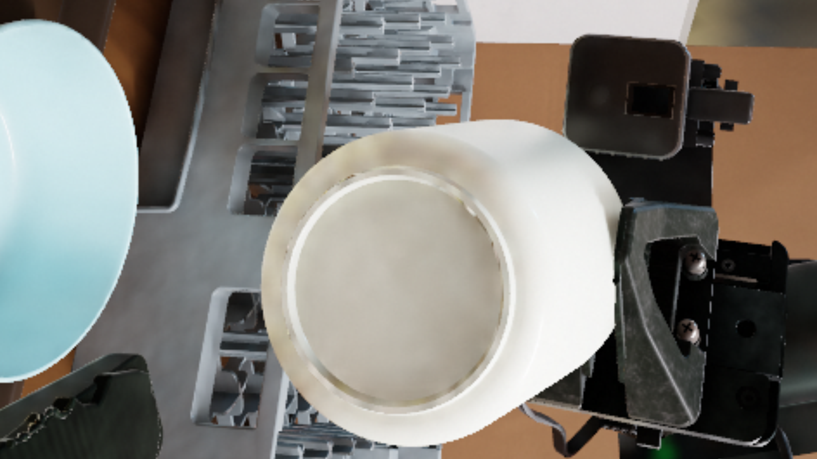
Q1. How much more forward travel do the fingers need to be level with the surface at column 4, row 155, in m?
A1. roughly 0.203 metres

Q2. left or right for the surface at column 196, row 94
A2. left

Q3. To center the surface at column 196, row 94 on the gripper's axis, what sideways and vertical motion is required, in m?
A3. left by 0.186 metres / down by 0.109 metres

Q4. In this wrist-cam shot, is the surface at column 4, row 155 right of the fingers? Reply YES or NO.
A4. NO

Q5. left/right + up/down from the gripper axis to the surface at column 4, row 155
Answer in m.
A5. left by 0.211 metres / down by 0.082 metres

